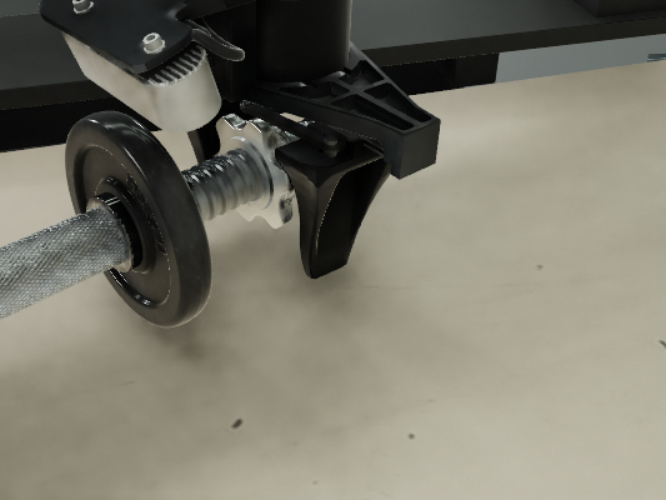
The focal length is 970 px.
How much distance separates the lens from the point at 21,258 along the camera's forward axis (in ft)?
1.187

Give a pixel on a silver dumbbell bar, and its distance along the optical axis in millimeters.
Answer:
[71,256], 371 millimeters

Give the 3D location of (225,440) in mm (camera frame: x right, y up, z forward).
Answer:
(-41, -73, 369)

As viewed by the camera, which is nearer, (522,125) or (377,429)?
(377,429)

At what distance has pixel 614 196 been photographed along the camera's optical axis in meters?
0.505

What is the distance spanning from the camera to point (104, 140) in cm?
37.3

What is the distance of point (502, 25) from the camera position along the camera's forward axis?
59.1 centimetres

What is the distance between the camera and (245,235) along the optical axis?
0.473m

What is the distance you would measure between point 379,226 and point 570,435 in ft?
0.498

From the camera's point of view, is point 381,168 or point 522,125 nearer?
point 381,168

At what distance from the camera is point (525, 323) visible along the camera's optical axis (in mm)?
425

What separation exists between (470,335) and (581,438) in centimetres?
6.8

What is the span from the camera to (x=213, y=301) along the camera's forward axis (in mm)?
433

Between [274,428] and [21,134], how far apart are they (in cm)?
31.3

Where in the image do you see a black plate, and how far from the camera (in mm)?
(181, 279), 369 mm

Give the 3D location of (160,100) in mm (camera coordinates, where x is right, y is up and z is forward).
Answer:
(-57, 49, 317)

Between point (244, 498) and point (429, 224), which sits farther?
point (429, 224)

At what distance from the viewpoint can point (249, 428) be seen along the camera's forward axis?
37.4 cm

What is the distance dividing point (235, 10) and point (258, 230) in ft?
0.480
